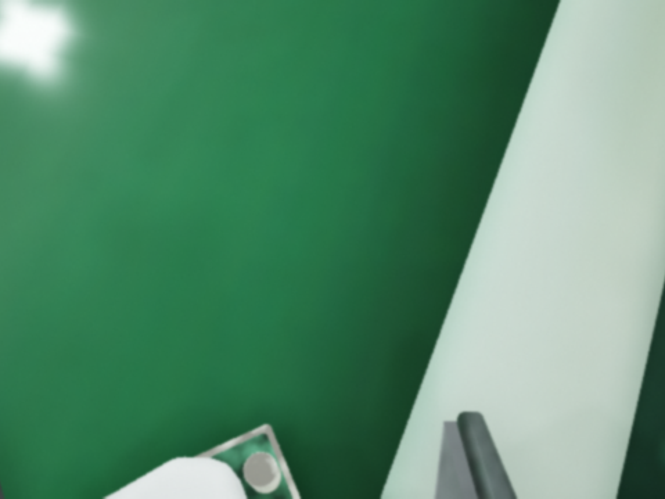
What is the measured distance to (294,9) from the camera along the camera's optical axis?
17.8 centimetres

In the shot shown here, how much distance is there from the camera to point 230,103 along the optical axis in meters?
0.164

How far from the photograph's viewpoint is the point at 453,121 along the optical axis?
163 mm

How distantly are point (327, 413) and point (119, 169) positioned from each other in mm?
77

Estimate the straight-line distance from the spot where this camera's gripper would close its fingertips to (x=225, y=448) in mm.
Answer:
16

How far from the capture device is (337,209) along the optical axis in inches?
6.00

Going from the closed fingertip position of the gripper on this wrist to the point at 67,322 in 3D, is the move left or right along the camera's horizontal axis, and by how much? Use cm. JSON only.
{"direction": "left", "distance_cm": 3.8}

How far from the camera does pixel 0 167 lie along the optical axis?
0.511ft

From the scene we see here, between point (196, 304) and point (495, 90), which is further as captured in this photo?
point (495, 90)

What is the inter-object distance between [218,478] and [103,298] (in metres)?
0.055

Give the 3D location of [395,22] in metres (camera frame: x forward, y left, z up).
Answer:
(0.176, -0.017, 0.061)

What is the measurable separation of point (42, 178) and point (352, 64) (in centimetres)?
8.3

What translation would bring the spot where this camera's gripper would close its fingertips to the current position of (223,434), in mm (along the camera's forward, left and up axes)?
(21, 2, 0)

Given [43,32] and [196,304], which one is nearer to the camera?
[196,304]

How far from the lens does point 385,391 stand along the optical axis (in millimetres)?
135

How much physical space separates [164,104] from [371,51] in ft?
0.183

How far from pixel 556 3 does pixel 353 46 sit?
0.188 ft

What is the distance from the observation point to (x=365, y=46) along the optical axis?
0.173 metres

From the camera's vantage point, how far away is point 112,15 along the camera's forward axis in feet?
0.577

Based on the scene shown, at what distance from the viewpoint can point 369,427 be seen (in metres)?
0.132

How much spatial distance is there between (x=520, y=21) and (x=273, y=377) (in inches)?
4.55

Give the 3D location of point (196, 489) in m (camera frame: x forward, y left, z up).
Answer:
(0.105, 0.022, -0.039)

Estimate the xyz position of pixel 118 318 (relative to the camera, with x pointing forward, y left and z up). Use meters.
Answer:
(0.141, 0.047, -0.015)

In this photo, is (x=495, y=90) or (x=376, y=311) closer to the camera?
(x=376, y=311)
